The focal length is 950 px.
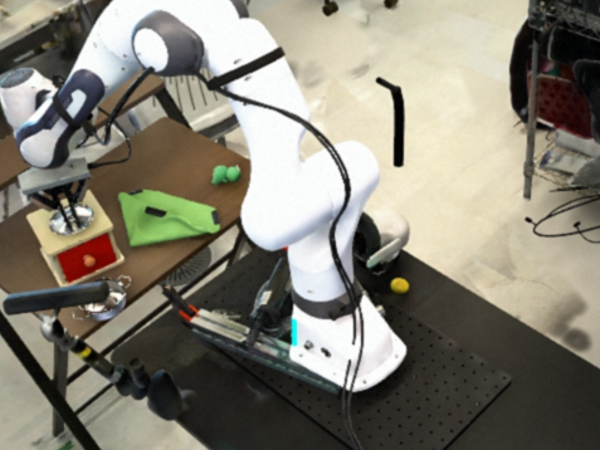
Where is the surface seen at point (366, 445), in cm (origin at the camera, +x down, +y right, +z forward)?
(38.2, 11.5, 163.2)

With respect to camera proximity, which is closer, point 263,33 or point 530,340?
point 263,33

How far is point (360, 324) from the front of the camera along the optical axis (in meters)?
1.655

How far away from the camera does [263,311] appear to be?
181.2 centimetres

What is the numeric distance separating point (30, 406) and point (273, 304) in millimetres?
1207

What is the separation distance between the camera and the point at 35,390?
2.765 m

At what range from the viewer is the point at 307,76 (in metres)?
3.792

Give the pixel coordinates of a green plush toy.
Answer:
[218, 172]

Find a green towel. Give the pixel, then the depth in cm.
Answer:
[162, 221], 214.5 cm

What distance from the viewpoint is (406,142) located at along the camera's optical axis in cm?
341.7

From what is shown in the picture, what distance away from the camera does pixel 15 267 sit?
2114 millimetres

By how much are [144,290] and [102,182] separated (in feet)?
1.310

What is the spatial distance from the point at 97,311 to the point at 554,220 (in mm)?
1649

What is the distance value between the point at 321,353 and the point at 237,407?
0.630ft

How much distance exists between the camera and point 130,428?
2.631 metres

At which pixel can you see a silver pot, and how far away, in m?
(111, 309), 1.939 m

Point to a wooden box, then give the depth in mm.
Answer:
(100,255), 2042 mm

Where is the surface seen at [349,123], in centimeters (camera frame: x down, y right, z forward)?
(-37.9, 18.4, 353.4)

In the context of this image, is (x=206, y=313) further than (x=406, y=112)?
No

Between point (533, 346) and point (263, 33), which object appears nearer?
point (263, 33)

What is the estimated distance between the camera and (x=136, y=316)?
2936mm
